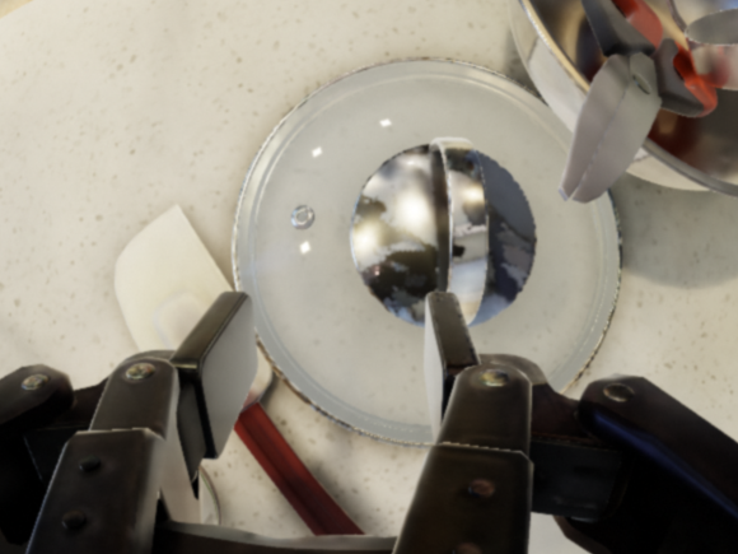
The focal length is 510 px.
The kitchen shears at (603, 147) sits 12.8 cm from the camera.
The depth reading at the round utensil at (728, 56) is 18.3 cm.
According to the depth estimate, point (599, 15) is 18.1 cm from the camera.
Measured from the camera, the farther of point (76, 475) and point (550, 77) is point (550, 77).
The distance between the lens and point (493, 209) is 19.3 cm.
